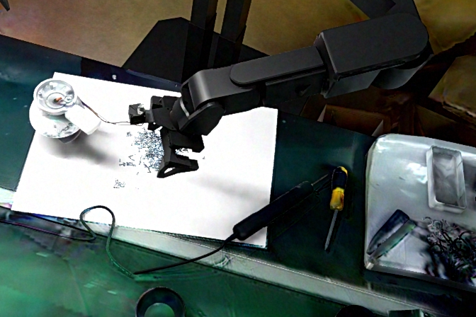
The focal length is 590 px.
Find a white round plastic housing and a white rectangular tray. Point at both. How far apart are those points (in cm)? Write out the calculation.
White round plastic housing: at (59, 91), depth ~ 115.7 cm
White rectangular tray: at (441, 187), depth ~ 122.9 cm
Difference in the image plane ~ 80.1 cm
Depth difference = 122.9 - 115.7 = 7.2 cm
Straight-line distance = sqrt(difference in the image plane**2 + depth difference**2) = sqrt(80.1**2 + 7.2**2) = 80.4 cm
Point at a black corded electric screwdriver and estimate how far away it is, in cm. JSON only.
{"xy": [246, 229], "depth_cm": 112.1}
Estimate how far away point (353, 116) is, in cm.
185.6
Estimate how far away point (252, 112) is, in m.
1.328
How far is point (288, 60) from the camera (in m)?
0.938
